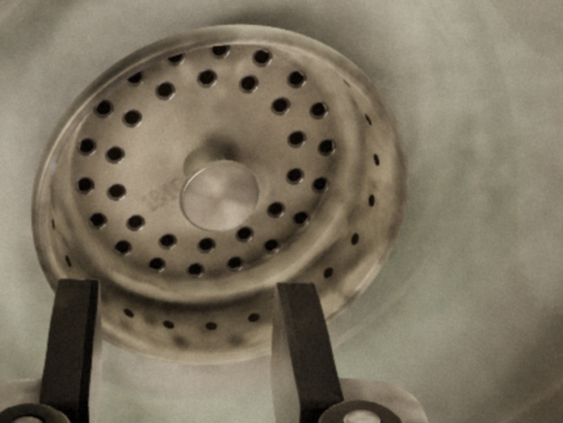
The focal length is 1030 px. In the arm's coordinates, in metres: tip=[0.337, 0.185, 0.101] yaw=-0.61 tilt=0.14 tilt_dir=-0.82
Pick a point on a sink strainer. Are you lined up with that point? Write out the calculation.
Sink strainer: at (260, 132)
Going straight down, the gripper lands at: (140, 173)
Error right in the image ≈ 0.028 m
Error up in the image ≈ 0.009 m
Image right, in the arm's axes = (cos(yaw), sin(yaw)) = (cos(-0.61), sin(-0.61)) = (0.820, -0.573)
Image up, in the arm's axes = (-sin(yaw), cos(yaw)) = (0.573, 0.820)
Move = error right × image right + error up × image up = 0.028 × (0.820, -0.573) + 0.009 × (0.573, 0.820) = (0.028, -0.009) m
Goal = tip + move = (0.337, 0.185) + (0.028, -0.009) = (0.365, 0.176) m
Length of the move = √(0.028² + (-0.009)²) = 0.029 m
Lined up (within 0.02 m)? 0.029 ≥ 0.02, so no
